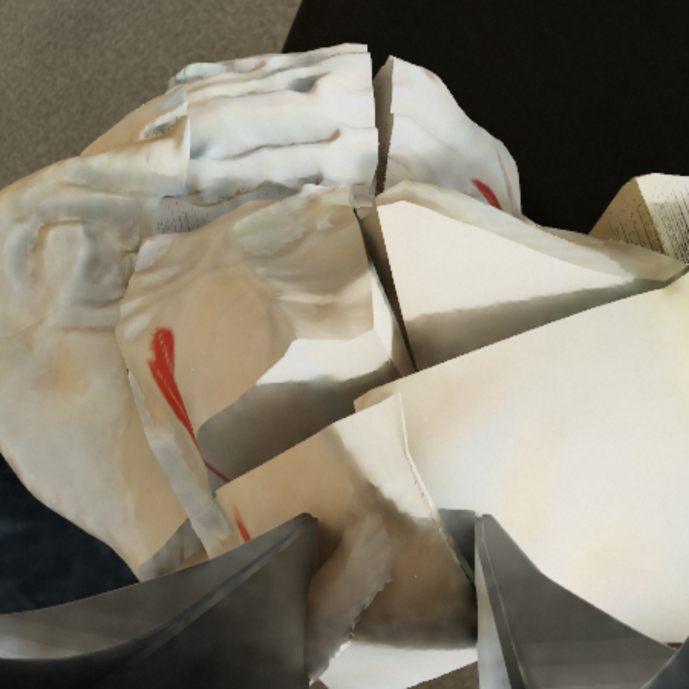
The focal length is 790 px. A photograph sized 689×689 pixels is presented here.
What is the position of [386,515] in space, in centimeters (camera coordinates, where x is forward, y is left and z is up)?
(11.3, -0.6, -2.5)

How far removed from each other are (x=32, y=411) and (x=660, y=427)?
15.0 centimetres

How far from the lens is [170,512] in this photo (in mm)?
178

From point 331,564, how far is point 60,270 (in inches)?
5.28

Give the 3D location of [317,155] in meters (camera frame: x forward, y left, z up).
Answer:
(0.212, 0.008, 0.051)

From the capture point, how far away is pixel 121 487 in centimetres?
18.8

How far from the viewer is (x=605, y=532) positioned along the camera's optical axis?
132 millimetres

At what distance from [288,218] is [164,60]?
2.840 feet

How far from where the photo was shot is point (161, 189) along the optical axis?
0.212 m

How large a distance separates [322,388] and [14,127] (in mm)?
1064

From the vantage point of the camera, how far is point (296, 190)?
209 millimetres

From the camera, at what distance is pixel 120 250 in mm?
217

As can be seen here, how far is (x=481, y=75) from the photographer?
15.03 inches

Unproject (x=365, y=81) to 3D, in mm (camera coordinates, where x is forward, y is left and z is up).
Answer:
(225, -5, 77)

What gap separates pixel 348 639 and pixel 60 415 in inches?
4.16

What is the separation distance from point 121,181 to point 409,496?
0.140 metres

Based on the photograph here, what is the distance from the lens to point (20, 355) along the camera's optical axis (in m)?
0.209

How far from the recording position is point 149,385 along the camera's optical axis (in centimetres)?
16.4
